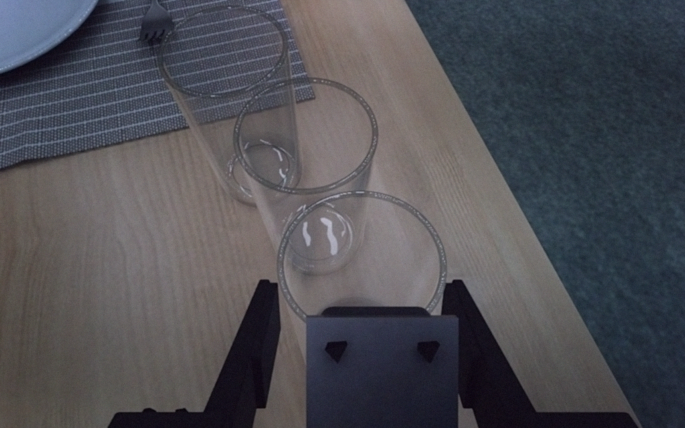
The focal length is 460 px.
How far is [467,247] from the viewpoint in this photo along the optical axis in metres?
0.296

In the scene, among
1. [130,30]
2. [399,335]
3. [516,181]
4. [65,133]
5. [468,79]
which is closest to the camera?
[399,335]

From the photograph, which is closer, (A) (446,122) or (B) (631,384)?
(A) (446,122)

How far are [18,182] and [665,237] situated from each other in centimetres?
110.0

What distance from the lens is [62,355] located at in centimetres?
26.5

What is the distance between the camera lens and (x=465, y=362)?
14.5cm

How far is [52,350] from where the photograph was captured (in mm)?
267

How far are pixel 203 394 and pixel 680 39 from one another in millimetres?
1481

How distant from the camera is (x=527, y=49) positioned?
47.51 inches

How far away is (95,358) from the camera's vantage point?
265 mm

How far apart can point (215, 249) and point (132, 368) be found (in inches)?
3.22

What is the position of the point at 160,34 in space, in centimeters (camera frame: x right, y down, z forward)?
(-14.5, -14.3, 36.7)

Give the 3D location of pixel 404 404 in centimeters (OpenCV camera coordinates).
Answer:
(1.1, 3.4, 8.2)

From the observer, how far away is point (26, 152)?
32.3cm

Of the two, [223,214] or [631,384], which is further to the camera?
[631,384]

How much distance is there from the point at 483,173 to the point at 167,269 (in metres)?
0.220

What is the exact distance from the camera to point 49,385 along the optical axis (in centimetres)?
25.8
